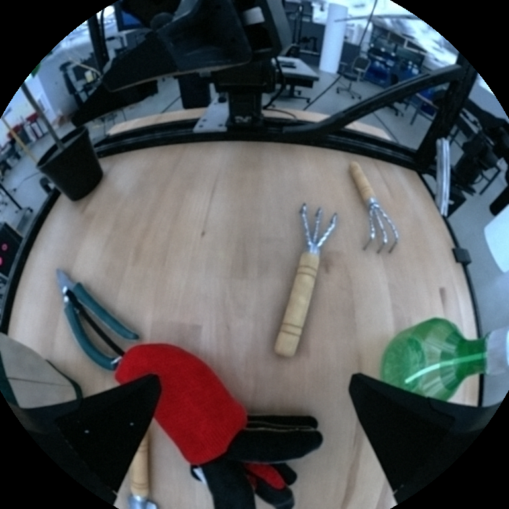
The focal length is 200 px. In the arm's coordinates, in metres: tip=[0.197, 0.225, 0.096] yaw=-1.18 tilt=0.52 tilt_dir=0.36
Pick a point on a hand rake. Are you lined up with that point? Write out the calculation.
Hand rake: at (289, 342)
Spot straight below the gripper: (253, 373)
Gap right in the picture ≈ 0.027 m
Gap up in the picture ≈ 0.024 m
Picture right, in the arm's axes = (cos(yaw), sin(yaw)) = (cos(-1.18), sin(-1.18)) = (0.381, -0.925)
Picture up, in the arm's axes = (-sin(yaw), cos(yaw)) = (0.925, 0.381)
Move = gap right * picture right + gap up * picture up = 0.027 * (0.381, -0.925) + 0.024 * (0.925, 0.381) = (0.032, -0.016) m
Goal = tip + move = (0.197, 0.225) + (0.032, -0.016) = (0.229, 0.209) m
Distance to move = sqrt(0.032^2 + (-0.016)^2) = 0.036 m
Lined up (within 0.02 m)? 0.036 >= 0.02, so no
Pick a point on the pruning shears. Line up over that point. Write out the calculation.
Pruning shears: at (99, 357)
Spot straight below the gripper: (253, 373)
Gap right in the picture ≈ -0.141 m
Gap up in the picture ≈ -0.007 m (measured in the arm's xy plane; from this camera angle, the point appears above the landing spot)
Picture right, in the arm's axes = (cos(yaw), sin(yaw)) = (cos(-1.18), sin(-1.18)) = (0.381, -0.925)
Picture up, in the arm's axes = (-sin(yaw), cos(yaw)) = (0.925, 0.381)
Move = gap right * picture right + gap up * picture up = -0.141 * (0.381, -0.925) + (-0.007) * (0.925, 0.381) = (-0.060, 0.128) m
Goal = tip + move = (0.197, 0.225) + (-0.060, 0.128) = (0.137, 0.353) m
Distance to move = sqrt((-0.060)^2 + 0.128^2) = 0.141 m
Lined up before the move (within 0.02 m)? 0.141 >= 0.02, so no
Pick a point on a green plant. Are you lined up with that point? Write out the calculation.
Green plant: at (74, 165)
Spot straight below the gripper: (253, 373)
Gap right in the picture ≈ -0.267 m
Gap up in the picture ≈ 0.223 m
Picture right, in the arm's axes = (cos(yaw), sin(yaw)) = (cos(-1.18), sin(-1.18)) = (0.381, -0.925)
Picture up, in the arm's axes = (-sin(yaw), cos(yaw)) = (0.925, 0.381)
Move = gap right * picture right + gap up * picture up = -0.267 * (0.381, -0.925) + 0.223 * (0.925, 0.381) = (0.105, 0.332) m
Goal = tip + move = (0.197, 0.225) + (0.105, 0.332) = (0.302, 0.557) m
Distance to move = sqrt(0.105^2 + 0.332^2) = 0.348 m
Lined up (within 0.02 m)? 0.348 >= 0.02, so no
